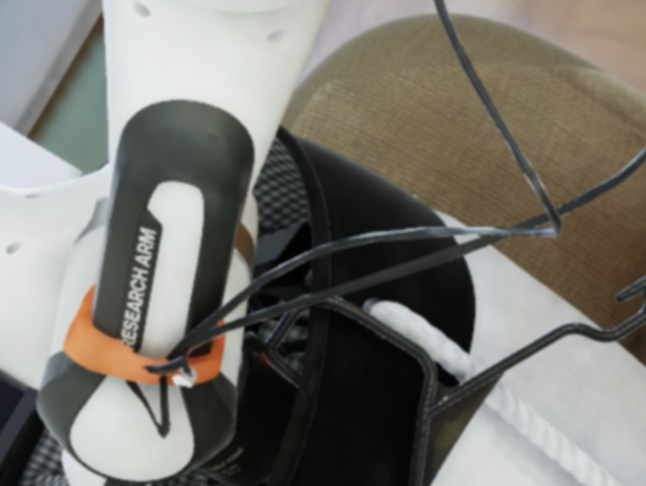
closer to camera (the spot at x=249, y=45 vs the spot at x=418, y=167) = the spot at x=249, y=45
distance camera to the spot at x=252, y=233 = 1.39 meters
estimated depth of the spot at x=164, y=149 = 1.19 meters
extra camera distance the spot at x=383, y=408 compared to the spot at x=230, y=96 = 0.23 meters
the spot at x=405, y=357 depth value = 1.43 meters
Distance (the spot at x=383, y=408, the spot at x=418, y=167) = 0.45 meters
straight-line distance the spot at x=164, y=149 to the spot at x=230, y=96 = 0.04 meters
